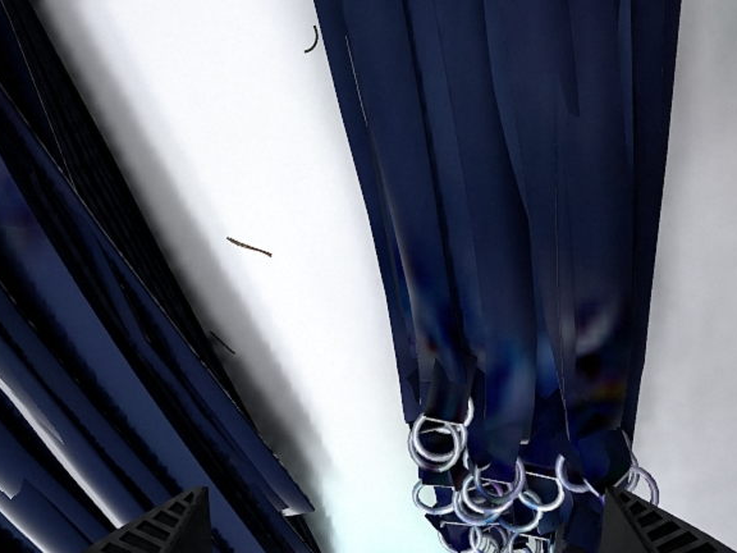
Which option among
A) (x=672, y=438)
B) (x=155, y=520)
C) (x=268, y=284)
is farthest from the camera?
(x=672, y=438)

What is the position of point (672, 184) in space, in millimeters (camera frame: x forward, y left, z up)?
(233, -124, 37)

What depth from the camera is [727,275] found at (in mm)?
248

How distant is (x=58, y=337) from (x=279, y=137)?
0.351 feet

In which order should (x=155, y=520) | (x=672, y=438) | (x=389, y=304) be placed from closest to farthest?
1. (x=155, y=520)
2. (x=389, y=304)
3. (x=672, y=438)

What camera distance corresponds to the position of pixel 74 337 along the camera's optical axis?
0.204 meters

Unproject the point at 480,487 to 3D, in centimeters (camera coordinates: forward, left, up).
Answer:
(23.1, -4.5, -8.4)

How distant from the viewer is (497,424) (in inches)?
8.97

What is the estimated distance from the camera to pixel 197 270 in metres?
0.257

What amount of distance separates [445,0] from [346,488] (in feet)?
0.768

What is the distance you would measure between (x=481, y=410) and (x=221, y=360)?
12.2 centimetres

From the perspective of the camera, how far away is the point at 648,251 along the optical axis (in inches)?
7.73

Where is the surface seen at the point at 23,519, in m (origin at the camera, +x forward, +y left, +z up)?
(0.228, 0.130, -0.092)

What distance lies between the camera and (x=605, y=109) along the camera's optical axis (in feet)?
0.552

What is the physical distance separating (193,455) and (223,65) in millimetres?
151

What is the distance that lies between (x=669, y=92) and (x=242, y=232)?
168 mm

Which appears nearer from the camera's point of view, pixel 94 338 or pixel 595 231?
pixel 595 231

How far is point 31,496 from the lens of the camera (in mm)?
221

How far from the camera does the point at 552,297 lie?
197 mm

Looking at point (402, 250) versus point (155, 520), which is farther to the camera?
point (402, 250)

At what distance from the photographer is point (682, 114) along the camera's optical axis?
8.74 inches

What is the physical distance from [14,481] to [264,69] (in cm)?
17.6

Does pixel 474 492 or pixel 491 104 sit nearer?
pixel 491 104
